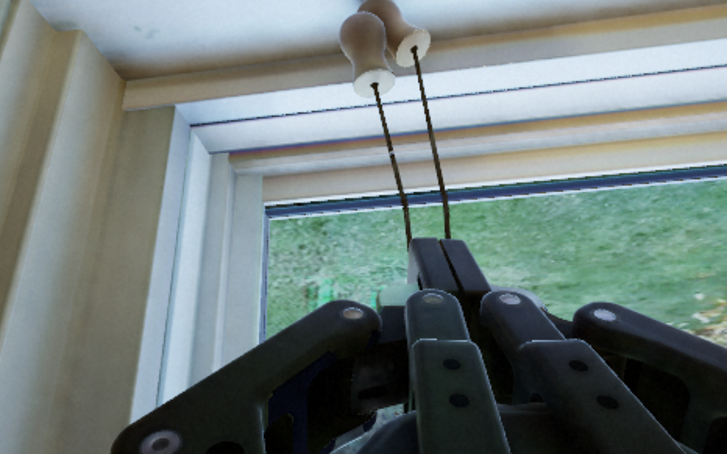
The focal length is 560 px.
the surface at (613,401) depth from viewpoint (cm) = 9
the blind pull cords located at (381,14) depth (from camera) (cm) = 21
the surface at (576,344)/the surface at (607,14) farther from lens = surface at (607,14)
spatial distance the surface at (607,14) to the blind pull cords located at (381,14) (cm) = 10
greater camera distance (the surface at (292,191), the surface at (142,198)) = surface at (292,191)
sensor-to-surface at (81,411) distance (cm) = 20
